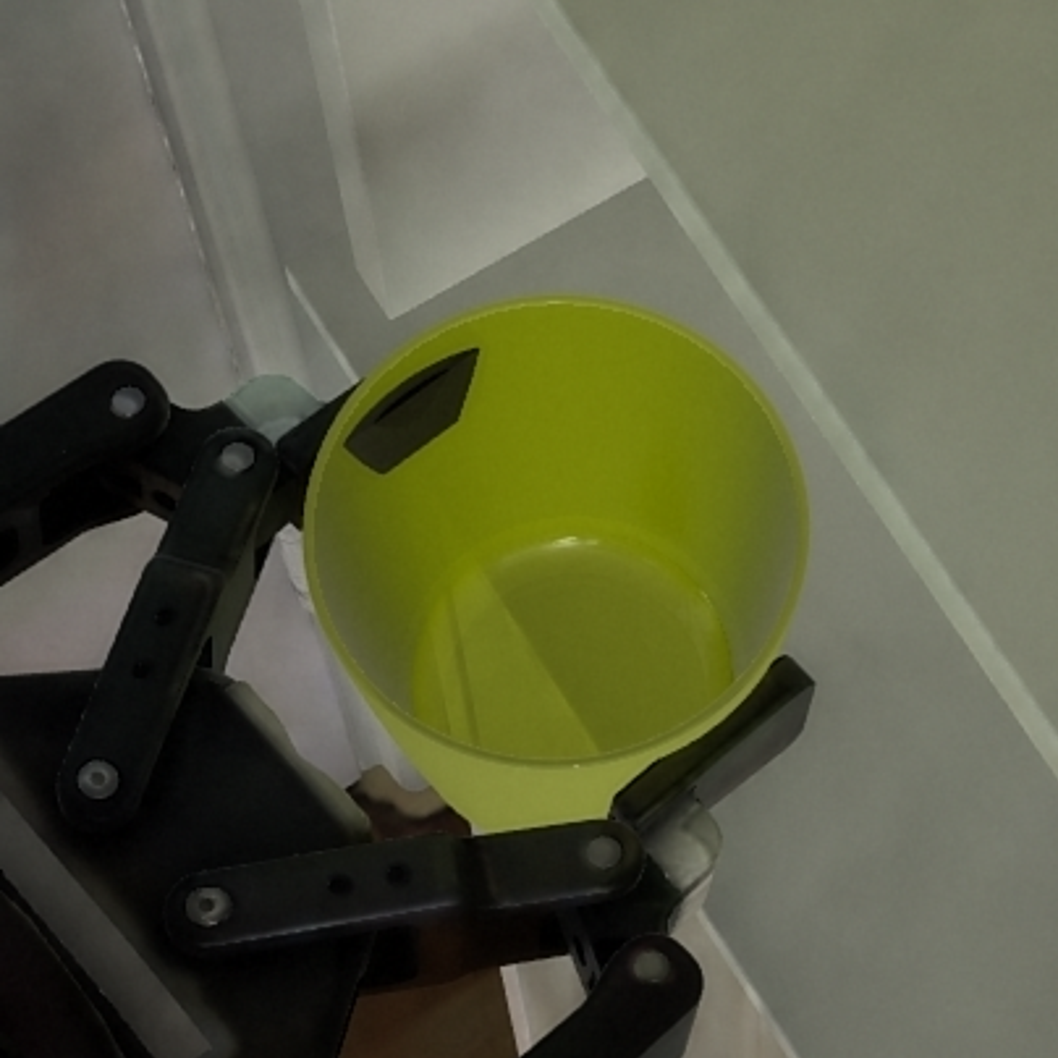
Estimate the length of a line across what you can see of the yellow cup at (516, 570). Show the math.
True span ≈ 7.7 cm
Endpoints: (365, 699), (748, 375)
Span in pixels = √((748 − 365)² + (699 − 375)²) = 502 px
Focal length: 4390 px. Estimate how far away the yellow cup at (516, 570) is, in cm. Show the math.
Distance = focal length × true span / span in pixels = 4390 × 7.7 / 502 = 67.3 cm
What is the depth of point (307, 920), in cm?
62.9
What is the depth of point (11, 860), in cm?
63.2
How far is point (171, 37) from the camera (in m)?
1.044
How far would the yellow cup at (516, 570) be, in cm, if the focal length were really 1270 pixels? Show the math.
Distance = focal length × true span / span in pixels = 1270 × 7.7 / 502 = 19.5 cm
